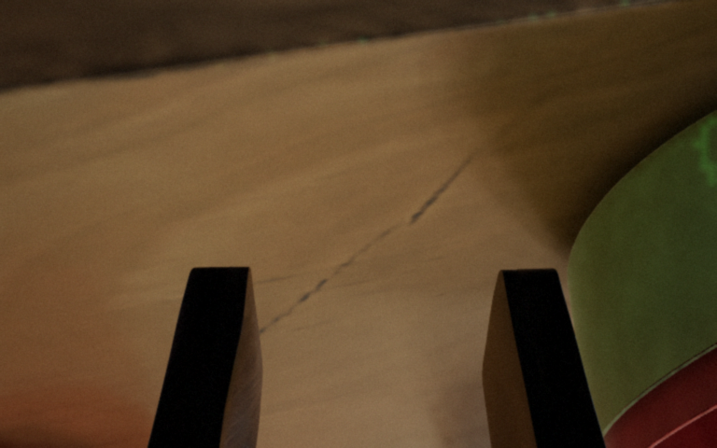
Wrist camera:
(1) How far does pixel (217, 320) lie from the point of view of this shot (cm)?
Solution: 9.0 cm
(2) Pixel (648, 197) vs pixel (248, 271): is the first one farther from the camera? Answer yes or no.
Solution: Yes
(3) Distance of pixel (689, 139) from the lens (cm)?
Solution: 16.0 cm
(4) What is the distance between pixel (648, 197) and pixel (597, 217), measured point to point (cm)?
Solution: 1.6 cm
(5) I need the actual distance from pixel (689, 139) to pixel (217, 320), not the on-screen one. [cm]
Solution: 10.9 cm
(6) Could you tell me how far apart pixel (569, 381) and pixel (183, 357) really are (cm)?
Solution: 4.0 cm
